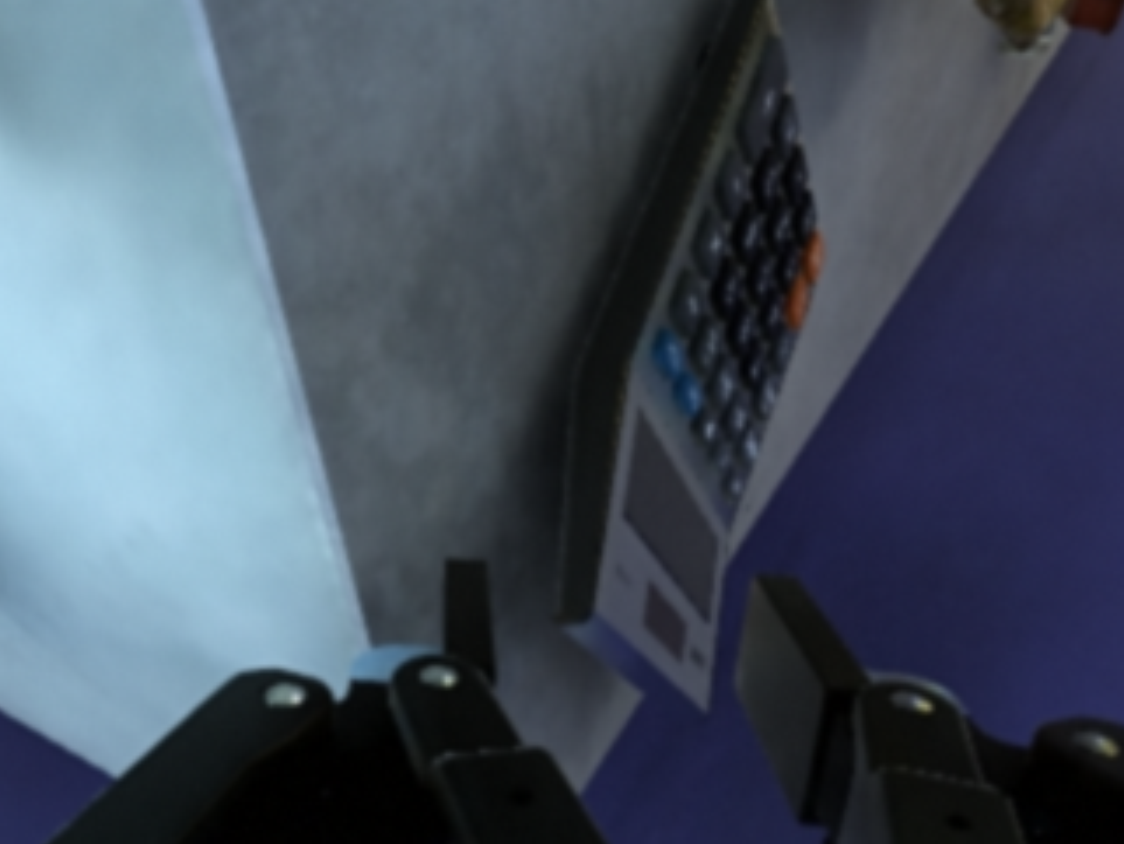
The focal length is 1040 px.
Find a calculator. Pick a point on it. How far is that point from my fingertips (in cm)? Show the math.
Where the fingertips would meet: pixel (612, 616), depth ≈ 17.2 cm
Calculator: pixel (649, 562), depth ≈ 21.1 cm
Forward = object depth − fingertip depth = 21.1 − 17.2 = 3.9 cm
Right of the fingertips ≈ 1.5 cm
Down from the fingertips ≈ -0.7 cm
Distance = √(forward² + right² + down²) = √(3.9² + 1.5² + (-0.7)²) = 4.2 cm
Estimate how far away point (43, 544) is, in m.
0.233
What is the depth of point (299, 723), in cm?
11.5
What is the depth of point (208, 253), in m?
0.138
